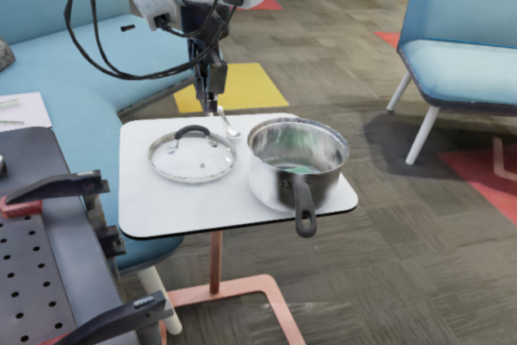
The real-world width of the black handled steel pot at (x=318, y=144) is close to 0.169 meters.
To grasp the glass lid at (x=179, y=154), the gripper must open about 0.108 meters.
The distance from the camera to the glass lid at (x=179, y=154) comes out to 0.783 meters.
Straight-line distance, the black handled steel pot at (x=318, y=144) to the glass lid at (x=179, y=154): 0.259 meters.
